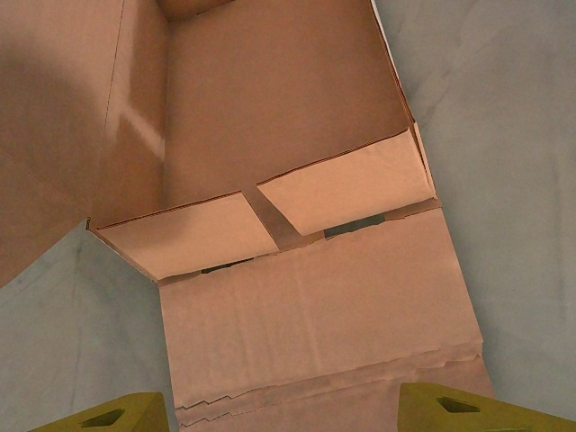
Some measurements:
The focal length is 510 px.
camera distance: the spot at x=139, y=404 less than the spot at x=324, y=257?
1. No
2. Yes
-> 2
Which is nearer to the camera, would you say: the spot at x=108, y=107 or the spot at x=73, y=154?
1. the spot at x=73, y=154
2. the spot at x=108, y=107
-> 1
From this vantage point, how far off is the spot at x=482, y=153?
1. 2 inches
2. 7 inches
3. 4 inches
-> 2
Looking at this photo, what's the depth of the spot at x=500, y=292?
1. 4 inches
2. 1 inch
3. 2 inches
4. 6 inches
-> 4
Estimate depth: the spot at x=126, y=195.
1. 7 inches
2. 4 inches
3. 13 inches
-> 1
